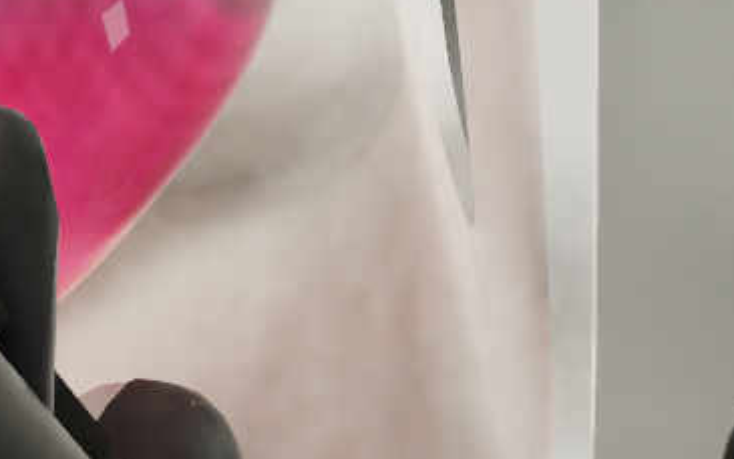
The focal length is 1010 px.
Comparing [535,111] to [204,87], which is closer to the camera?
[535,111]

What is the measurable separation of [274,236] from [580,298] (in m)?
0.114

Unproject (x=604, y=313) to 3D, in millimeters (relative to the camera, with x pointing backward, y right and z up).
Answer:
(-210, 50, -17)

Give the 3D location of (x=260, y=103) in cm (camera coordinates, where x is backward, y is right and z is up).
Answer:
(-16.3, -1.7, 2.0)

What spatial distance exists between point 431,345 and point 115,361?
0.057 metres

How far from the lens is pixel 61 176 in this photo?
0.096 m

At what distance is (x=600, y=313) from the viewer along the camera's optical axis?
0.210 meters

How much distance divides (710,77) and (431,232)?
6.4 cm

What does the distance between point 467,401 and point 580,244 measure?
6.7 centimetres

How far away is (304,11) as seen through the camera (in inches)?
5.93

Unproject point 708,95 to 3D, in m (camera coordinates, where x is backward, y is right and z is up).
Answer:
(-0.169, 0.058, 0.023)

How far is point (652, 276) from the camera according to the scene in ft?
0.665

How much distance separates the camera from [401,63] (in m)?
0.150

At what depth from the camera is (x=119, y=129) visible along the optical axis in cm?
9.6

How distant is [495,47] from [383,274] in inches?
3.78

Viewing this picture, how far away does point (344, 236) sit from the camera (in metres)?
0.159

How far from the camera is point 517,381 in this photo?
0.077 m

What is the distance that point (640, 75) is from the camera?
165mm

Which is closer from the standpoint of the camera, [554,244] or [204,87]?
[554,244]
